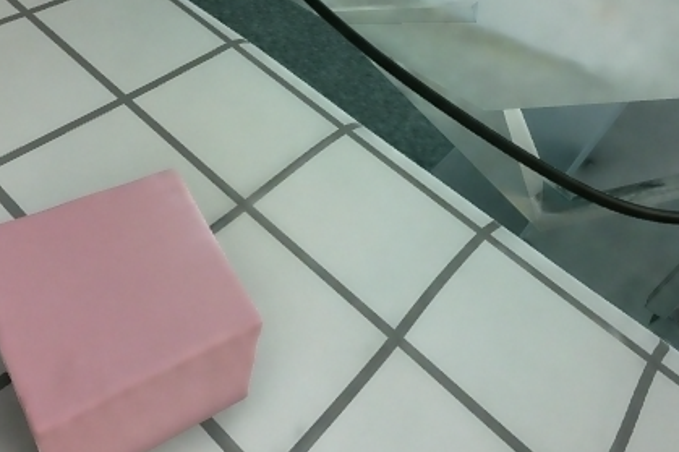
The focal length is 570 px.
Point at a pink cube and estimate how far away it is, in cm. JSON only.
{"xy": [85, 337], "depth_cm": 8.0}
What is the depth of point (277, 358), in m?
0.12
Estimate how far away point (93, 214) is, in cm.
9.3
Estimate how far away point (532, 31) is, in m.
0.17
